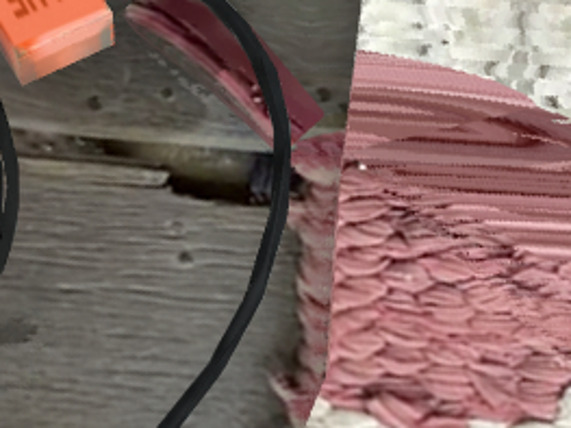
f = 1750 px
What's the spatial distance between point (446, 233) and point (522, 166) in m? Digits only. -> 0.038
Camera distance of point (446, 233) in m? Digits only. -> 0.594
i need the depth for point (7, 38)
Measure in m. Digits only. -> 0.615
